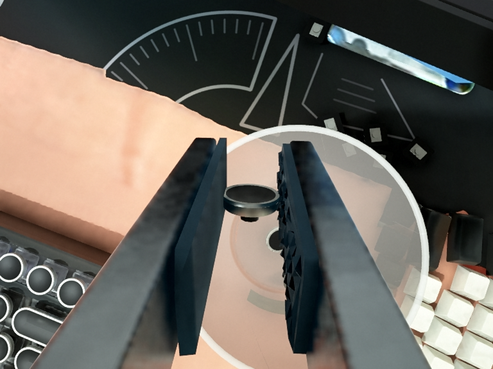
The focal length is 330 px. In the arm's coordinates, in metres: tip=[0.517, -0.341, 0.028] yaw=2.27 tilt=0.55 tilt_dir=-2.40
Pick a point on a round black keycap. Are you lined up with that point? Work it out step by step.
Round black keycap: pixel (14, 261)
Going straight down, the gripper lands at: (257, 202)
Offset right in the picture ~ -0.136 m
Offset up in the picture ~ -0.042 m
Picture right, in the arm's axes = (cos(yaw), sin(yaw)) = (cos(2.27), sin(2.27)) = (-0.644, 0.765)
Picture up, in the arm's axes = (-sin(yaw), cos(yaw)) = (-0.765, -0.644)
Move = offset right * picture right + offset up * picture up = -0.136 * (-0.644, 0.765) + (-0.042) * (-0.765, -0.644) = (0.120, -0.077) m
Target = tip + move = (0.517, -0.341) + (0.120, -0.077) = (0.637, -0.418) m
Length of the move = sqrt(0.120**2 + (-0.077)**2) = 0.143 m
Lined up (within 0.02 m)? 0.143 >= 0.02, so no
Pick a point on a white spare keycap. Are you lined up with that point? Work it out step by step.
White spare keycap: pixel (443, 332)
Going straight down, the gripper lands at: (257, 202)
Offset right in the picture ~ 0.113 m
Offset up in the picture ~ -0.073 m
Picture right, in the arm's axes = (cos(yaw), sin(yaw)) = (cos(2.27), sin(2.27)) = (-0.644, 0.765)
Picture up, in the arm's axes = (-sin(yaw), cos(yaw)) = (-0.765, -0.644)
Move = offset right * picture right + offset up * picture up = 0.113 * (-0.644, 0.765) + (-0.073) * (-0.765, -0.644) = (-0.017, 0.133) m
Target = tip + move = (0.517, -0.341) + (-0.017, 0.133) = (0.500, -0.208) m
Length of the move = sqrt((-0.017)**2 + 0.133**2) = 0.134 m
Lined up (within 0.02 m)? 0.134 >= 0.02, so no
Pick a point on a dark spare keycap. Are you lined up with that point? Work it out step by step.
Dark spare keycap: pixel (458, 231)
Going straight down, the gripper lands at: (257, 202)
Offset right in the picture ~ 0.125 m
Offset up in the picture ~ -0.013 m
Picture right, in the arm's axes = (cos(yaw), sin(yaw)) = (cos(2.27), sin(2.27)) = (-0.644, 0.765)
Picture up, in the arm's axes = (-sin(yaw), cos(yaw)) = (-0.765, -0.644)
Move = offset right * picture right + offset up * picture up = 0.125 * (-0.644, 0.765) + (-0.013) * (-0.765, -0.644) = (-0.071, 0.104) m
Target = tip + move = (0.517, -0.341) + (-0.071, 0.104) = (0.446, -0.237) m
Length of the move = sqrt((-0.071)**2 + 0.104**2) = 0.126 m
Lined up (within 0.02 m)? 0.126 >= 0.02, so no
